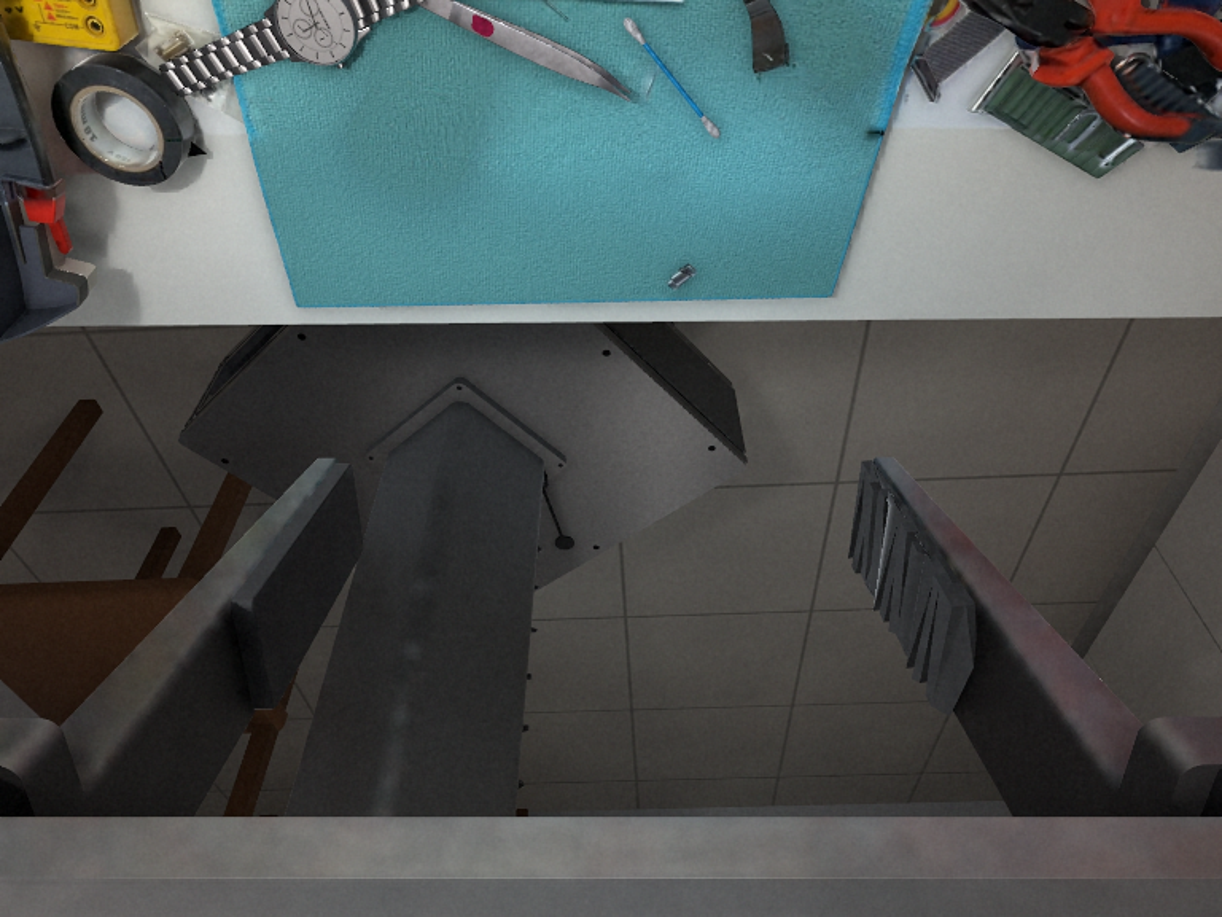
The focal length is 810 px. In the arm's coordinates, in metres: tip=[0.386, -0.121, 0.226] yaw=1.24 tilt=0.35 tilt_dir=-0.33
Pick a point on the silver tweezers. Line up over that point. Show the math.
Silver tweezers: at (586, 72)
Where the gripper would land: (607, 15)
Gap right in the image: about -0.010 m
Gap up in the image: about -0.023 m
Image right, in the arm's axes = (cos(yaw), sin(yaw)) = (cos(1.24), sin(1.24)) = (0.325, 0.946)
Image up, in the arm's axes = (-sin(yaw), cos(yaw)) = (-0.946, 0.325)
Move = gap right * image right + gap up * image up = -0.010 * (0.325, 0.946) + (-0.023) * (-0.946, 0.325) = (0.019, -0.017) m
Goal = tip + move = (0.386, -0.121) + (0.019, -0.017) = (0.405, -0.138) m
Length of the move = sqrt(0.019^2 + (-0.017)^2) = 0.025 m
Lined up before moving (within 0.02 m)? 0.025 >= 0.02, so no
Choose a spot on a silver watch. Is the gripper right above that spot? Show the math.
Silver watch: at (331, 23)
Where the gripper would land: (607, 15)
Gap right in the image: about -0.131 m
Gap up in the image: about -0.001 m
Image right, in the arm's axes = (cos(yaw), sin(yaw)) = (cos(1.24), sin(1.24)) = (0.325, 0.946)
Image up, in the arm's axes = (-sin(yaw), cos(yaw)) = (-0.946, 0.325)
Move = gap right * image right + gap up * image up = -0.131 * (0.325, 0.946) + (-0.001) * (-0.946, 0.325) = (-0.042, -0.124) m
Goal = tip + move = (0.386, -0.121) + (-0.042, -0.124) = (0.344, -0.245) m
Length of the move = sqrt((-0.042)^2 + (-0.124)^2) = 0.131 m
Lined up (within 0.02 m)? 0.131 >= 0.02, so no
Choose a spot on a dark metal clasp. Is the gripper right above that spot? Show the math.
Dark metal clasp: at (775, 53)
Where the gripper would land: (607, 15)
Gap right in the image: about 0.083 m
Gap up in the image: about -0.016 m
Image right, in the arm's axes = (cos(yaw), sin(yaw)) = (cos(1.24), sin(1.24)) = (0.325, 0.946)
Image up, in the arm's axes = (-sin(yaw), cos(yaw)) = (-0.946, 0.325)
Move = gap right * image right + gap up * image up = 0.083 * (0.325, 0.946) + (-0.016) * (-0.946, 0.325) = (0.042, 0.073) m
Goal = tip + move = (0.386, -0.121) + (0.042, 0.073) = (0.428, -0.048) m
Length of the move = sqrt(0.042^2 + 0.073^2) = 0.084 m
Lined up (within 0.02 m)? 0.084 >= 0.02, so no
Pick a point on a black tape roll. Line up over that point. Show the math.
Black tape roll: at (99, 77)
Where the gripper would land: (607, 15)
Gap right in the image: about -0.247 m
Gap up in the image: about -0.023 m
Image right, in the arm's axes = (cos(yaw), sin(yaw)) = (cos(1.24), sin(1.24)) = (0.325, 0.946)
Image up, in the arm's axes = (-sin(yaw), cos(yaw)) = (-0.946, 0.325)
Move = gap right * image right + gap up * image up = -0.247 * (0.325, 0.946) + (-0.023) * (-0.946, 0.325) = (-0.059, -0.241) m
Goal = tip + move = (0.386, -0.121) + (-0.059, -0.241) = (0.327, -0.362) m
Length of the move = sqrt((-0.059)^2 + (-0.241)^2) = 0.248 m
Lined up before moving (within 0.02 m)? 0.248 >= 0.02, so no
